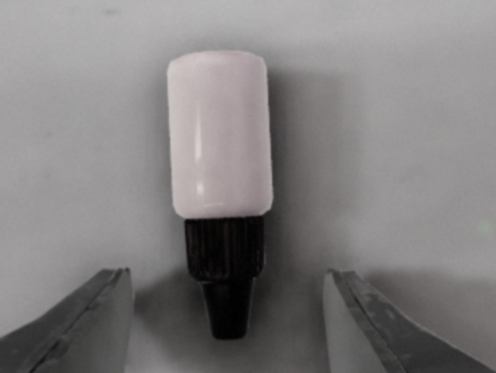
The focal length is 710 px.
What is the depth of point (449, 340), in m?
0.152
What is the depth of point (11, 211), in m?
0.153
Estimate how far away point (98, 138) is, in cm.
15.4
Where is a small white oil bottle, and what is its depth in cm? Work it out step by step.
Pixel: (236, 153)
Edge pixels: (215, 51), (223, 217)
Size in the image = sqrt((223 - 215)^2 + (217 - 51)^2) = 166 px
Physical size: about 3.1 cm
Distance = focal length * physical size / size in the image = 710 * 3.1 / 166 = 13.3 cm
